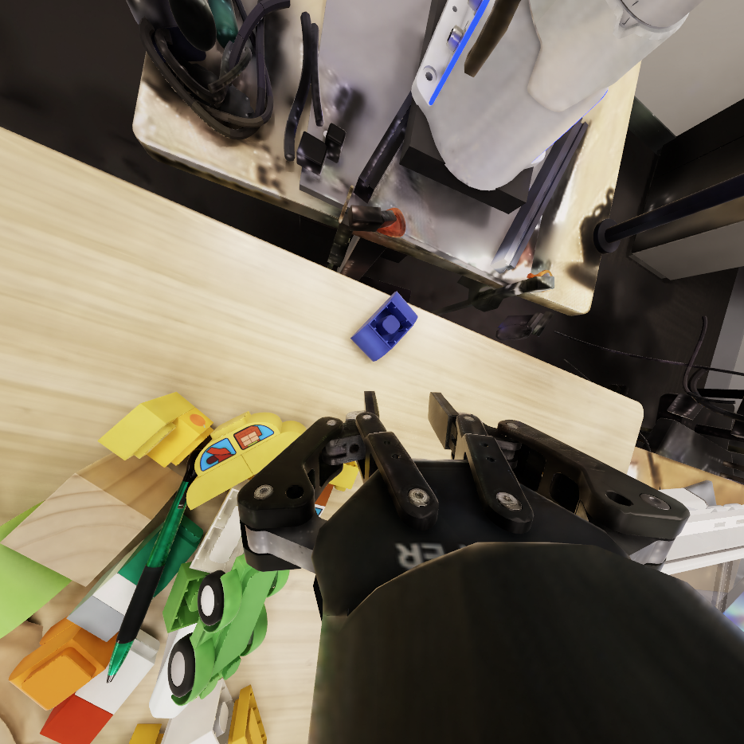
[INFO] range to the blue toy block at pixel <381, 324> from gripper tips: 0.079 meters
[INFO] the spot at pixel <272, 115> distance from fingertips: 0.370 meters
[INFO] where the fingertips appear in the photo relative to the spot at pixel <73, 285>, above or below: Below
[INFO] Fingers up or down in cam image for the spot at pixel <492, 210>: Up
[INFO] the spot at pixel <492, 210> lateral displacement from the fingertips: Right by 0.166 meters
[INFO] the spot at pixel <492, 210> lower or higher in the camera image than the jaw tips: Higher
